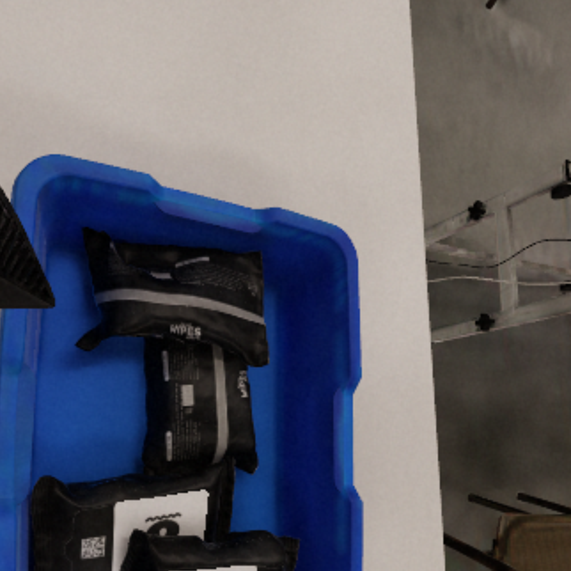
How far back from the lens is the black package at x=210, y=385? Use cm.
Roughly 37.4 centimeters.

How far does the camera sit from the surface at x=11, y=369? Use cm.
Depth: 28.4 centimeters.

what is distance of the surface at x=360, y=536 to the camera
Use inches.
Estimated at 14.3 inches.

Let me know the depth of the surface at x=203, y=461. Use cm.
37.1 centimeters.

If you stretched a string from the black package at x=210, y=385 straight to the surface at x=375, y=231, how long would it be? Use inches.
Somewhere around 10.0 inches.

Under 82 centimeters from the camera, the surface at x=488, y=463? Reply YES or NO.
NO

